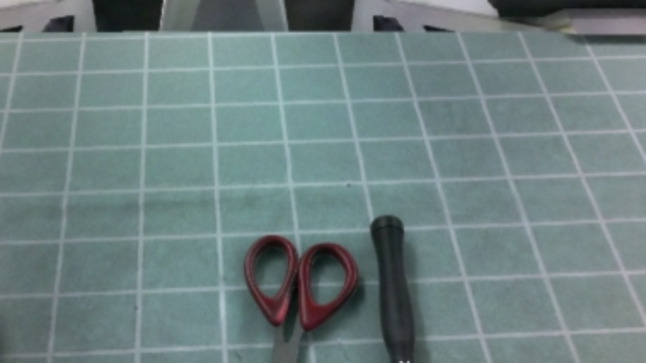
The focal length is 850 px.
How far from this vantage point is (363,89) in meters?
0.603

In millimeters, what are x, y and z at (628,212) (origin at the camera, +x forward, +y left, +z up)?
(543, -187, -19)

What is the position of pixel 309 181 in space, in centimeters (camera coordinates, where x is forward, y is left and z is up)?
(53.8, 0.9, 0.0)

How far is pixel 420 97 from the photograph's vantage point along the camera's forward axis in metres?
0.601

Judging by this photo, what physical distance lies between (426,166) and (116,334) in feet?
0.746

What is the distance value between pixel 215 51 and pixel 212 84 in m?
0.036

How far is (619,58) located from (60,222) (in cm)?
41.9

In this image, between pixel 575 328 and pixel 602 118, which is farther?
pixel 602 118

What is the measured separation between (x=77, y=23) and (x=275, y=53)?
0.818ft

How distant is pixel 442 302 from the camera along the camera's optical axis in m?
0.484

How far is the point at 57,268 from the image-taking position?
0.477 m

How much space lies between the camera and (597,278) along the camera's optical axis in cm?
50.6

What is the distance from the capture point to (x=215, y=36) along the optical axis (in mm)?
632

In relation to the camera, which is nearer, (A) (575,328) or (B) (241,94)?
(A) (575,328)

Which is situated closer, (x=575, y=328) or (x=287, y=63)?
(x=575, y=328)

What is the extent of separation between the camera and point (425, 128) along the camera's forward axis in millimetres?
580

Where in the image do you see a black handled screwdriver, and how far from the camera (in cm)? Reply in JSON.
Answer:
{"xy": [392, 329], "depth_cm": 44.8}

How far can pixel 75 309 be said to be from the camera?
1.506ft
